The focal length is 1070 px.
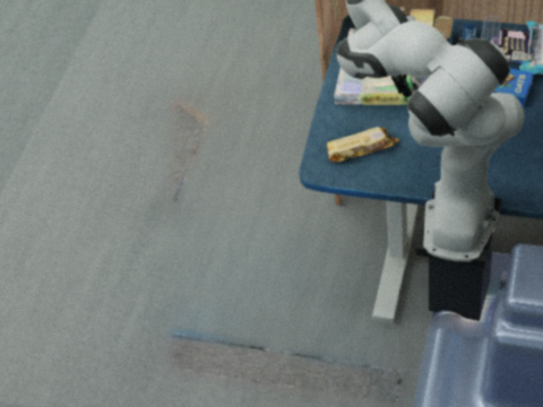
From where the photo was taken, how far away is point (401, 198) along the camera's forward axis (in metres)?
2.774

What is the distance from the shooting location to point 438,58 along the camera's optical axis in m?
2.109

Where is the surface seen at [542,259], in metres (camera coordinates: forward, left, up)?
(2.557, -0.646, -0.134)

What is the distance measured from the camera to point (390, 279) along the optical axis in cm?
346.5

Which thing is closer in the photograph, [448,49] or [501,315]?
[448,49]

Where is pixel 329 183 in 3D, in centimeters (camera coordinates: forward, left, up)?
(282.3, -15.4, 5.2)

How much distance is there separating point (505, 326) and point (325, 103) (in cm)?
84.6

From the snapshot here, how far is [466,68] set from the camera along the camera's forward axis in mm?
2065

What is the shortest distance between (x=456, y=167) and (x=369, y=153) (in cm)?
42.2

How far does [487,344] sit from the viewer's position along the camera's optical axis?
2851 mm

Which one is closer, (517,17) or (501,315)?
(501,315)

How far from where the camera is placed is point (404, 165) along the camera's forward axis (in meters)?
2.834

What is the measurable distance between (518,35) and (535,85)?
0.200 m

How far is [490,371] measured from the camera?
2649mm

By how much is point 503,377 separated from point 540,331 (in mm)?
181

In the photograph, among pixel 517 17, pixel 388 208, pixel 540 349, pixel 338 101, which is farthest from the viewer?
pixel 517 17

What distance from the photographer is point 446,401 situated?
9.044 ft
